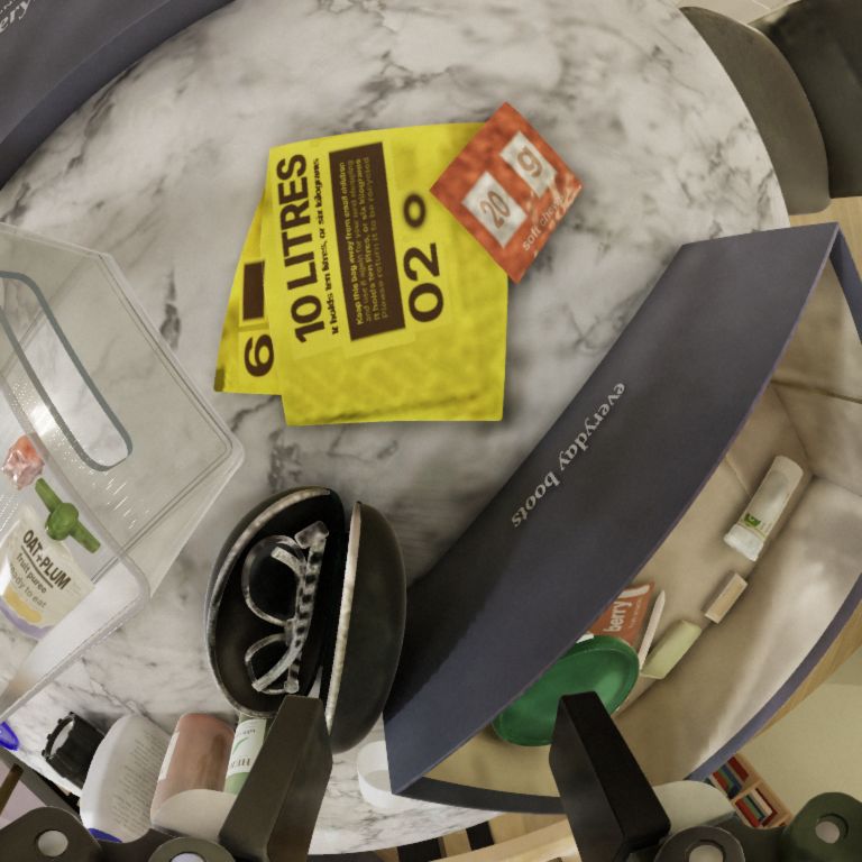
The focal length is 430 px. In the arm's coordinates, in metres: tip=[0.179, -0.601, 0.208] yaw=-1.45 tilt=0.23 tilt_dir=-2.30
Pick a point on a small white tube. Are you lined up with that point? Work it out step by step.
Small white tube: pixel (768, 509)
Going straight down, the gripper lands at: (389, 475)
Error right in the picture ≈ 0.272 m
Error up in the picture ≈ -0.040 m
Picture right, in the arm's axes = (cos(yaw), sin(yaw)) = (cos(-1.45), sin(-1.45)) = (0.121, -0.993)
Picture up, in the arm's axes = (-sin(yaw), cos(yaw)) = (0.993, 0.121)
Move = error right * picture right + error up * picture up = 0.272 * (0.121, -0.993) + (-0.040) * (0.993, 0.121) = (-0.007, -0.275) m
New position = tip + move = (0.179, -0.601) + (-0.007, -0.275) = (0.172, -0.876) m
Distance to move = sqrt((-0.007)^2 + (-0.275)^2) = 0.275 m
Lined up (within 0.02 m)? 0.275 >= 0.02, so no
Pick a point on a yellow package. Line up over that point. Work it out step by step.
Yellow package: pixel (348, 333)
Going straight down, the gripper lands at: (389, 475)
Error right in the picture ≈ -0.018 m
Error up in the picture ≈ 0.074 m
Picture right, in the arm's axes = (cos(yaw), sin(yaw)) = (cos(-1.45), sin(-1.45)) = (0.121, -0.993)
Picture up, in the arm's axes = (-sin(yaw), cos(yaw)) = (0.993, 0.121)
Move = error right * picture right + error up * picture up = -0.018 * (0.121, -0.993) + 0.074 * (0.993, 0.121) = (0.071, 0.027) m
New position = tip + move = (0.179, -0.601) + (0.071, 0.027) = (0.250, -0.574) m
Distance to move = sqrt(0.071^2 + 0.027^2) = 0.076 m
Already lined up (within 0.02 m)? 0.076 >= 0.02, so no
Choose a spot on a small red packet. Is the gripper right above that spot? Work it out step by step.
Small red packet: pixel (501, 195)
Going straight down, the gripper lands at: (389, 475)
Error right in the picture ≈ 0.056 m
Error up in the picture ≈ 0.143 m
Picture right, in the arm's axes = (cos(yaw), sin(yaw)) = (cos(-1.45), sin(-1.45)) = (0.121, -0.993)
Picture up, in the arm's axes = (-sin(yaw), cos(yaw)) = (0.993, 0.121)
Move = error right * picture right + error up * picture up = 0.056 * (0.121, -0.993) + 0.143 * (0.993, 0.121) = (0.149, -0.038) m
New position = tip + move = (0.179, -0.601) + (0.149, -0.038) = (0.328, -0.639) m
Distance to move = sqrt(0.149^2 + (-0.038)^2) = 0.154 m
Lined up (within 0.02 m)? 0.154 >= 0.02, so no
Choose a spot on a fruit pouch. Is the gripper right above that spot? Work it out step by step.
Fruit pouch: pixel (35, 561)
Going straight down, the gripper lands at: (389, 475)
Error right in the picture ≈ -0.224 m
Error up in the picture ≈ -0.040 m
Picture right, in the arm's axes = (cos(yaw), sin(yaw)) = (cos(-1.45), sin(-1.45)) = (0.121, -0.993)
Picture up, in the arm's axes = (-sin(yaw), cos(yaw)) = (0.993, 0.121)
Move = error right * picture right + error up * picture up = -0.224 * (0.121, -0.993) + (-0.040) * (0.993, 0.121) = (-0.067, 0.218) m
New position = tip + move = (0.179, -0.601) + (-0.067, 0.218) = (0.112, -0.383) m
Distance to move = sqrt((-0.067)^2 + 0.218^2) = 0.228 m
Lined up (within 0.02 m)? 0.228 >= 0.02, so no
